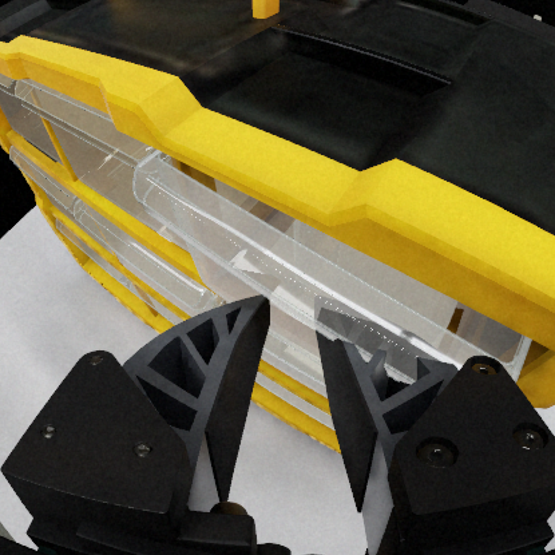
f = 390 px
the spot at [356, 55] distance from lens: 0.11 meters
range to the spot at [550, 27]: 0.92 meters
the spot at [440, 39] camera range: 0.13 meters
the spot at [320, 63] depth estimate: 0.12 meters
